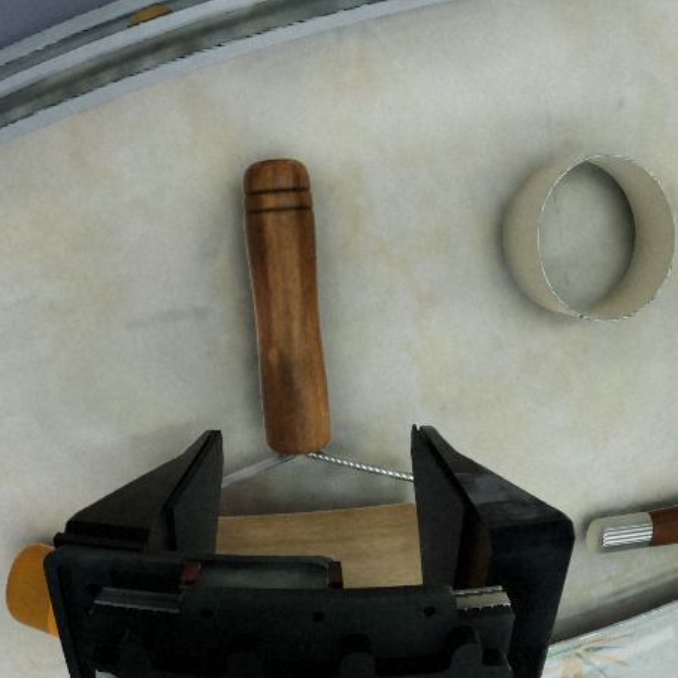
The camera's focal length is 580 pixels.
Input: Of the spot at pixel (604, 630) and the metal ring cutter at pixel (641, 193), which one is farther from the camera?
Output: The spot at pixel (604, 630).
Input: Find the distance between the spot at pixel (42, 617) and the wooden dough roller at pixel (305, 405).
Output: Around 16.0 centimetres.
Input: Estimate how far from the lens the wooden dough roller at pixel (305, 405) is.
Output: Around 22.1 centimetres.
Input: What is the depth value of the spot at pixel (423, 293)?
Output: Around 24.6 centimetres.
